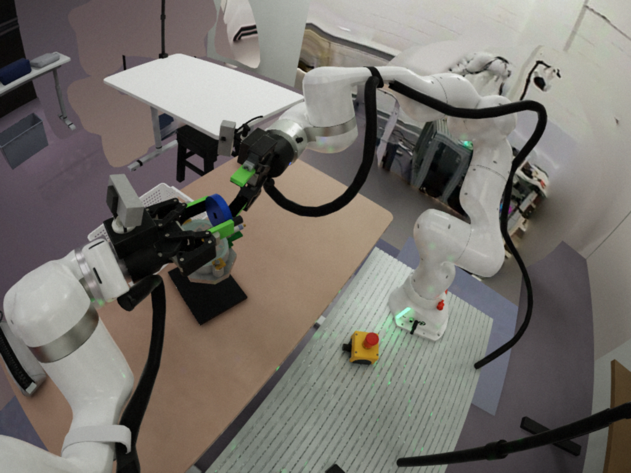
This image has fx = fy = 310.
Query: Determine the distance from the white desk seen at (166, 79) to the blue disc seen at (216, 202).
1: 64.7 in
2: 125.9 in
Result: 1
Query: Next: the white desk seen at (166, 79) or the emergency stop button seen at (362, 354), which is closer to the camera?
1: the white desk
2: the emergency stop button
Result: 2
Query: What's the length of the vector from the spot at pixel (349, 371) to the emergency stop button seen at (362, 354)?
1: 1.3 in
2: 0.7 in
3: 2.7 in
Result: 3
